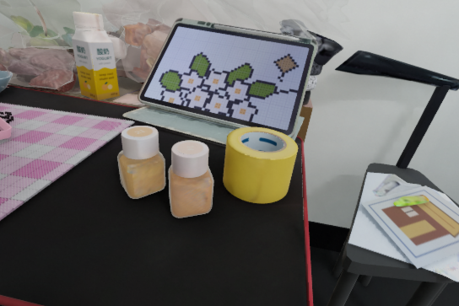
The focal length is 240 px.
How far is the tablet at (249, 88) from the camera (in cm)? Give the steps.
Real size ≈ 25.8 cm
Edges: (148, 72), (304, 97)
Size in pixels = √((304 - 148)² + (97 - 72)²) = 158 px
Depth = focal length × real size / size in pixels = 240 × 25.8 / 158 = 39.2 cm
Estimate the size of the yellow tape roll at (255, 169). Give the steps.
Real size ≈ 6.5 cm
Edges: (224, 158), (292, 172)
Size in pixels = √((292 - 224)² + (172 - 158)²) = 69 px
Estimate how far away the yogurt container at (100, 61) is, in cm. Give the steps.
Real size ≈ 11.3 cm
Edges: (90, 31), (100, 100)
Size in pixels = √((100 - 90)² + (100 - 31)²) = 70 px
Depth = focal length × real size / size in pixels = 240 × 11.3 / 70 = 38.7 cm
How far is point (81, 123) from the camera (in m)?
0.31
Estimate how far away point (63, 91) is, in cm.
42.9
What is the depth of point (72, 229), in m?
0.17
